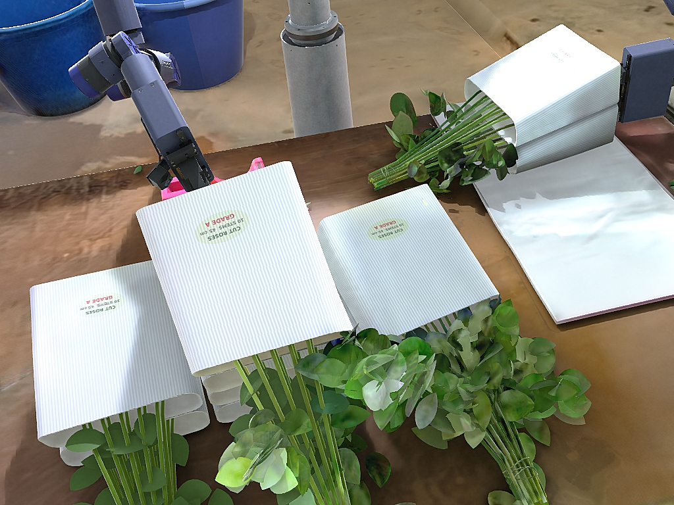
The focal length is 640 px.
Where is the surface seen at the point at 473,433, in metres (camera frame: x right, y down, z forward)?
(0.171, 0.227, 0.796)

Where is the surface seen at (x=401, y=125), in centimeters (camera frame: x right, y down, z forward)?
(12.9, -25.5, 128.4)

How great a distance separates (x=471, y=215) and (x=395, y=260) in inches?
12.32

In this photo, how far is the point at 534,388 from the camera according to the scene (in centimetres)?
81.6

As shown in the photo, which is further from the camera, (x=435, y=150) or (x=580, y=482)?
(x=435, y=150)

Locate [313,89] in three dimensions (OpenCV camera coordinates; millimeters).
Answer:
(-60, -419, 1638)

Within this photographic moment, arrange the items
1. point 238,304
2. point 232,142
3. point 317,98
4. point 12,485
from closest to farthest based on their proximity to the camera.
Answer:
point 238,304
point 12,485
point 317,98
point 232,142

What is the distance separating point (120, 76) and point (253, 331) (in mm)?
473

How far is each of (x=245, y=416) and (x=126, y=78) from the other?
0.506 m

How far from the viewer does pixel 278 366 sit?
2.342 ft

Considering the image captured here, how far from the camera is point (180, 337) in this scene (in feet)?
2.332

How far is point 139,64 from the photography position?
899mm

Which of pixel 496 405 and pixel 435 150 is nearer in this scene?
pixel 496 405

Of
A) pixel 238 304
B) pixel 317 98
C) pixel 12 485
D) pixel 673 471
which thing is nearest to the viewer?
pixel 238 304

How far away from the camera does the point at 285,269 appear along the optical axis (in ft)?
2.376

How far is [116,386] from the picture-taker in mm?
799

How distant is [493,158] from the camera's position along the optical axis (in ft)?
3.853

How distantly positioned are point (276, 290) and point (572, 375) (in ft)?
1.351

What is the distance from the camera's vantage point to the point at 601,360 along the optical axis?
3.025 feet

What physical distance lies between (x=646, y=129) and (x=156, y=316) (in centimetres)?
105.3

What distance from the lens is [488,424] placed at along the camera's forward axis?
79.6 cm

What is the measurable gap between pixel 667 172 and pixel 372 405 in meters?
0.862

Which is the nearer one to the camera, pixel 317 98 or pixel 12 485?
pixel 12 485
